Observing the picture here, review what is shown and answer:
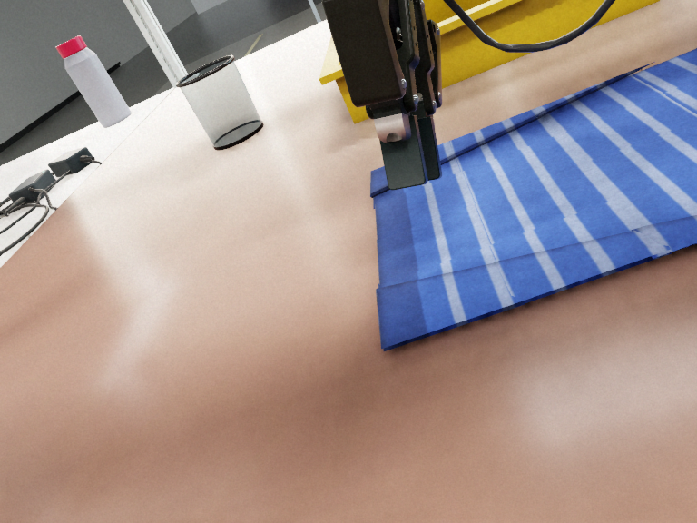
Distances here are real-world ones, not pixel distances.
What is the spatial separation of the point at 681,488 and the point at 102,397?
0.366 m

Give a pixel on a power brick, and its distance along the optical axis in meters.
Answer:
[62,165], 1.198 meters

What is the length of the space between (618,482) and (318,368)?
0.179 m

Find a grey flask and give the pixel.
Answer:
[109, 114]

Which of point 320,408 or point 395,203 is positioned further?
point 395,203

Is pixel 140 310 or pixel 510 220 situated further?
pixel 140 310

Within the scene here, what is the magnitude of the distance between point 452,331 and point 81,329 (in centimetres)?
36.7

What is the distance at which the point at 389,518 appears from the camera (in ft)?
0.840

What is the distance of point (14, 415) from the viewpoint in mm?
468

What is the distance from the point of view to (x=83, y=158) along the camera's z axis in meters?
1.187

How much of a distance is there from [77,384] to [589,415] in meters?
0.373

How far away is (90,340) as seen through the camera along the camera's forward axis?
0.526 meters

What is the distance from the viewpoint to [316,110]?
0.844m

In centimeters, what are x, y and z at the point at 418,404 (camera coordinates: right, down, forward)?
(3.5, 7.0, 30.4)

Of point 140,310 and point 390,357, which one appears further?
point 140,310

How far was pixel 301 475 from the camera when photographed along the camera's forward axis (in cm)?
29.7

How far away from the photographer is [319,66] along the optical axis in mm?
1077

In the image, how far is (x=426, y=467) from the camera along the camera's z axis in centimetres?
27.0

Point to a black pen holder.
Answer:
[217,79]

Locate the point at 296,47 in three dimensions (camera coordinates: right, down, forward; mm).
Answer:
(-114, -468, 1350)
